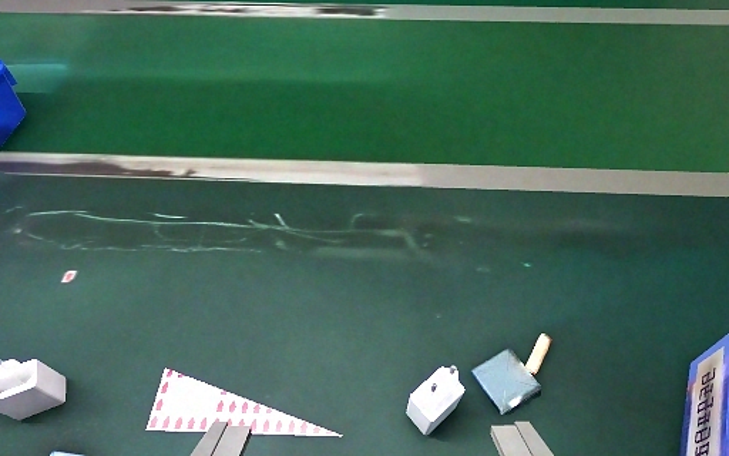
1. Must the end effector translate rightward to align with the tan stick seen at (541, 351)?
yep
2. Must the end effector translate rightward to align with the white charger seen at (29, 385)?
nope
3. Must the end effector translate rightward to align with the blue-grey block seen at (509, 375)?
yep
4. Must the end effector translate rightward to align with point (187, 405)?
nope
